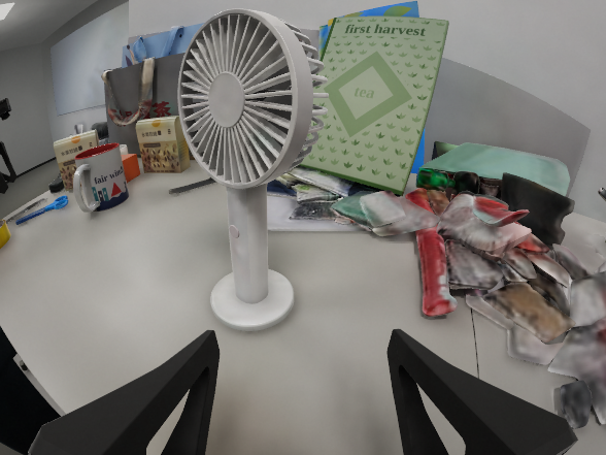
<question>At what distance from the camera does the whitish green sachet at [400, 215] appear? I need it in inches. Number only.</question>
<answer>12.2</answer>
<question>How far does the cream box at [165, 139] lie from the point of view of this shot? I need it in inches. Number only.</question>
<answer>19.0</answer>
<question>Report the depth value at the white desk fan at [256, 149]. I need it in inches. Number only.</question>
<answer>5.7</answer>
<question>Would the surface at [404, 15] be more than 9 inches from the camera in this shot?</question>
<answer>Yes</answer>
<question>The translucent grey packet at [587, 361] is how far from the camera? I need it in inches. Number only.</question>
<answer>5.3</answer>
